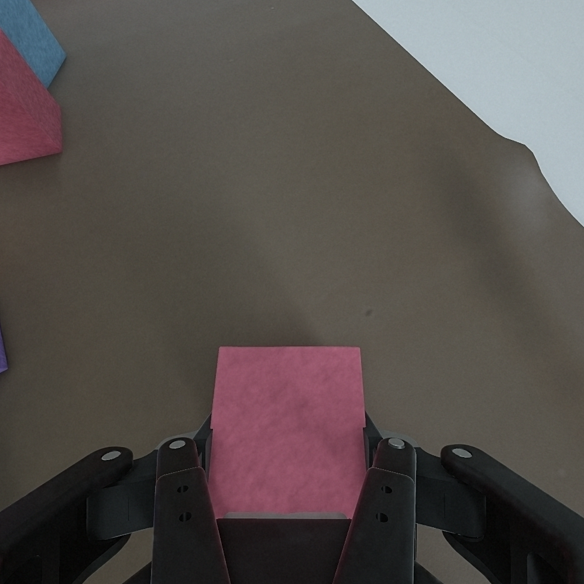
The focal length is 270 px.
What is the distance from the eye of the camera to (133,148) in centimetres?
24.3

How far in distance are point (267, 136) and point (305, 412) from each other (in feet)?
0.779

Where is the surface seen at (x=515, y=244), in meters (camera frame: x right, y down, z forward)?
(0.169, -0.036, 0.207)

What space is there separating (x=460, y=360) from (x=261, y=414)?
14.0cm

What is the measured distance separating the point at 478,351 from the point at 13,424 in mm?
293

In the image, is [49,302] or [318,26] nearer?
[49,302]

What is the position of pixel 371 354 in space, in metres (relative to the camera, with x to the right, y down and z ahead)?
(0.052, 0.041, 0.179)

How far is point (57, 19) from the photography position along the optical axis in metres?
0.315

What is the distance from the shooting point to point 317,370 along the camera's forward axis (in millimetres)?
115

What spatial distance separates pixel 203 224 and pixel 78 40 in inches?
11.54

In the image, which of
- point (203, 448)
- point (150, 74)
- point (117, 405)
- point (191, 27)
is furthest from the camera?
point (191, 27)

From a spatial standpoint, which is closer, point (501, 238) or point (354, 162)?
point (501, 238)

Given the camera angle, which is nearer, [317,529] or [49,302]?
[317,529]

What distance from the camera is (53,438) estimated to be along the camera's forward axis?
0.529 feet

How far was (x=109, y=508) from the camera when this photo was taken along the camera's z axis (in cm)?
8.0

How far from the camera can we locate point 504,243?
0.684 feet

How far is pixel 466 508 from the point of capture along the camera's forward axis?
0.080 metres

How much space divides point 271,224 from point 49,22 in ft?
1.243

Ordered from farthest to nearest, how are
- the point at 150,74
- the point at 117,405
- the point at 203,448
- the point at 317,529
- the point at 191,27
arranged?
the point at 191,27, the point at 150,74, the point at 117,405, the point at 203,448, the point at 317,529

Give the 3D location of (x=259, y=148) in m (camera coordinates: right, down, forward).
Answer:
(-0.029, -0.128, 0.244)

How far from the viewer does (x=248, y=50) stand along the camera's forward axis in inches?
11.60

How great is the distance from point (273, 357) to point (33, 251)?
0.216m

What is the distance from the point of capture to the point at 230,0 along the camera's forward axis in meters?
0.330
